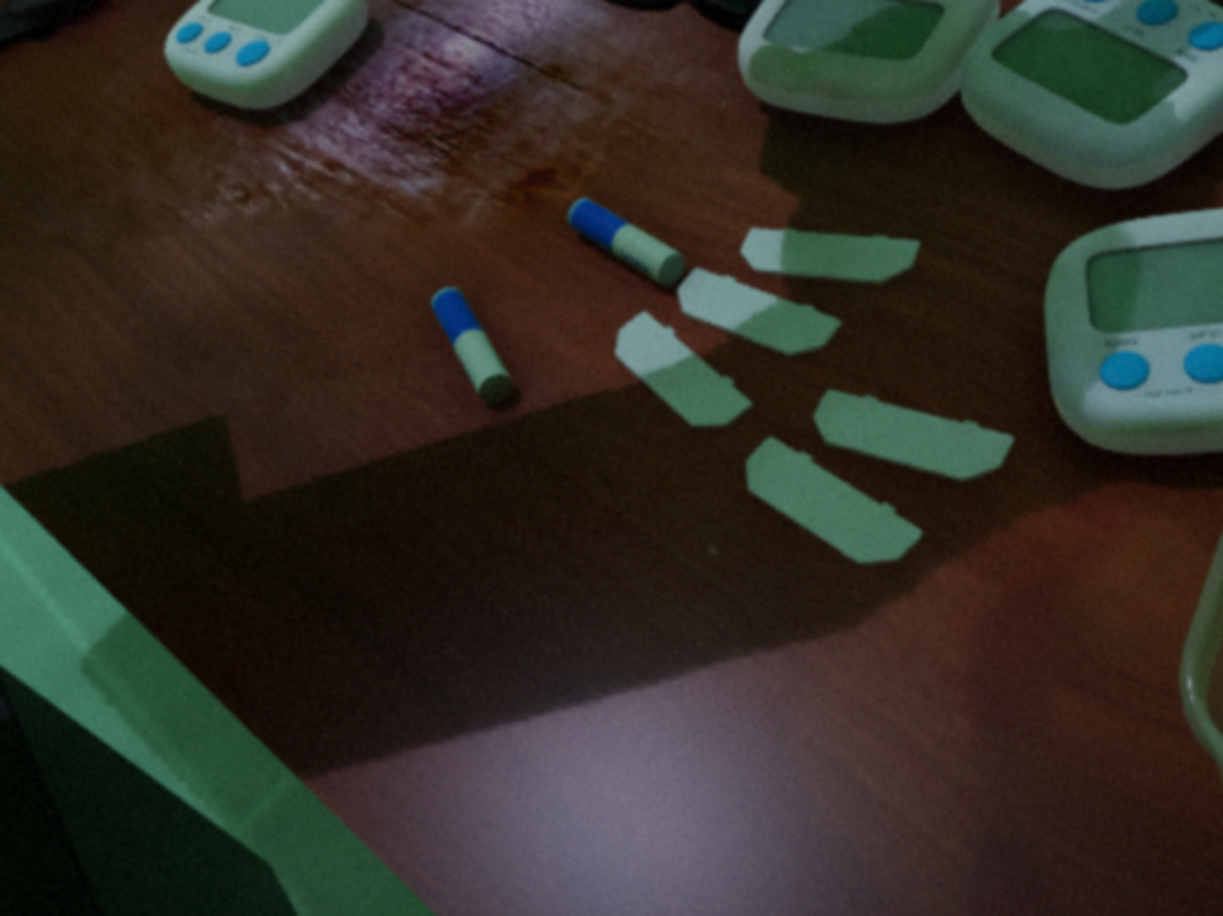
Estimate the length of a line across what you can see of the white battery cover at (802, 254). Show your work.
True size ≈ 5.1 cm
Edge pixels: (741, 250), (913, 262)
Size in pixels = √((913 - 741)² + (262 - 250)²) = 172 px
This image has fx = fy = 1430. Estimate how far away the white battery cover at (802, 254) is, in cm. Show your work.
Depth = focal length · true size / size in pixels = 1430 · 5.1 / 172 = 42.4 cm
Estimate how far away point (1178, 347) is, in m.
0.332
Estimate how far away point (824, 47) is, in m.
0.435
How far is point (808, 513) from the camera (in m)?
0.357
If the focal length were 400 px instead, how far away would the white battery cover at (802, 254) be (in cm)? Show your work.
Depth = focal length · true size / size in pixels = 400 · 5.1 / 172 = 11.9 cm
